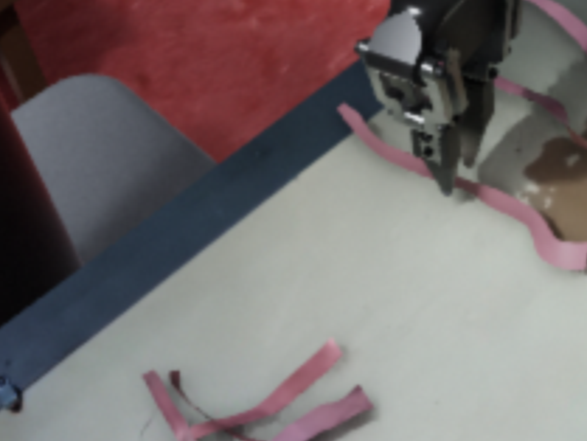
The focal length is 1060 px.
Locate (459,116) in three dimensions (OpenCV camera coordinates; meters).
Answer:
(0.075, -0.048, 0.493)

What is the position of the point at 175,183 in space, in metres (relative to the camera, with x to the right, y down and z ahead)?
(-0.106, -0.033, 0.936)

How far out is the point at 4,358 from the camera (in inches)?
21.24

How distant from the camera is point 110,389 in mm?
521

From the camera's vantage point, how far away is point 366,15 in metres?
1.39

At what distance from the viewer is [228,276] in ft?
1.81

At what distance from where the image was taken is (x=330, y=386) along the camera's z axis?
509mm

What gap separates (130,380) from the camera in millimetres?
523

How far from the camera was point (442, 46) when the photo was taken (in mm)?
450

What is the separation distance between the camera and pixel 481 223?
1.814 ft
